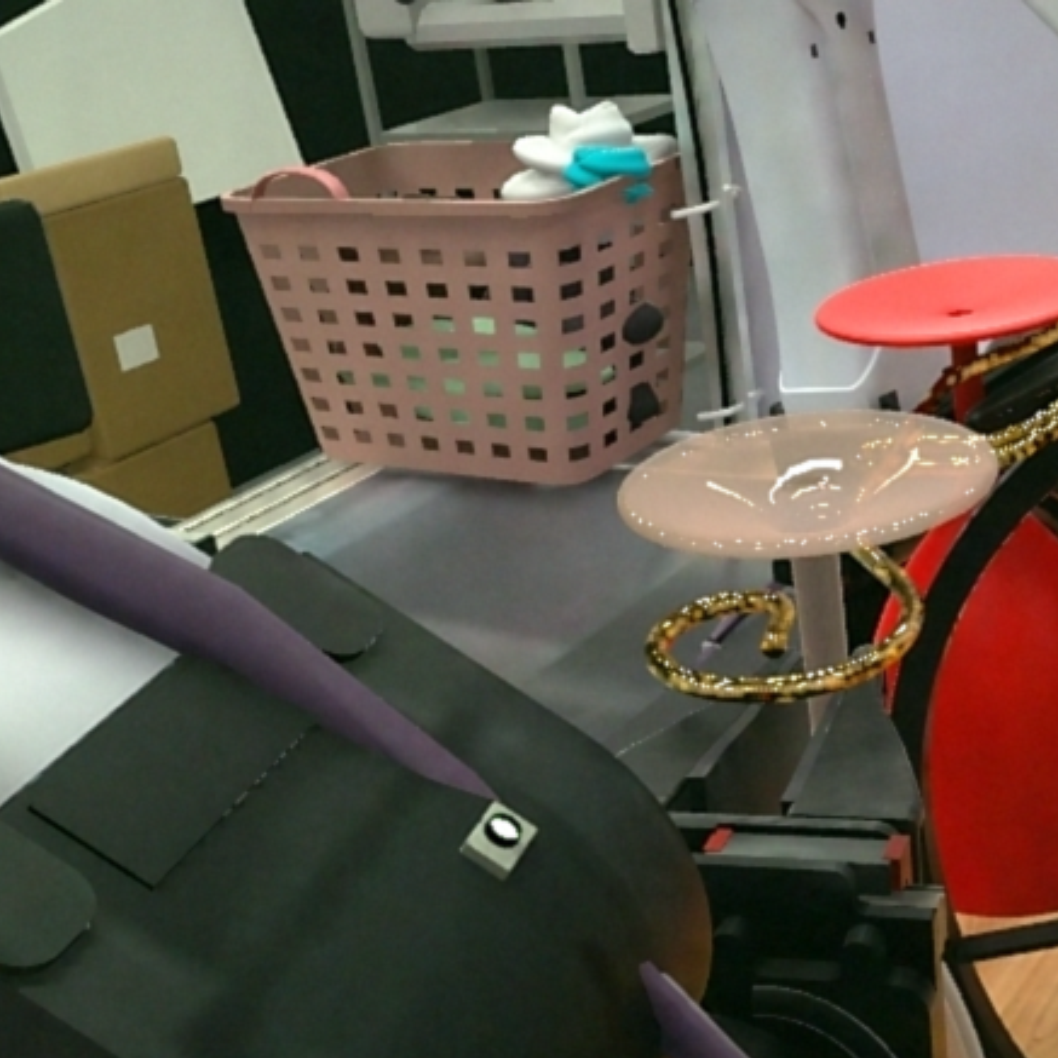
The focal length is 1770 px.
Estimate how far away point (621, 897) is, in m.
0.18
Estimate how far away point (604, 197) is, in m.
1.07
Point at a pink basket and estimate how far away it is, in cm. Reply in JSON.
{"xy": [550, 451], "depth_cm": 113.8}
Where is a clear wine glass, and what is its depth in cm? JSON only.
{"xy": [863, 466], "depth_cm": 33.6}
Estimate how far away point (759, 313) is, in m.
1.15
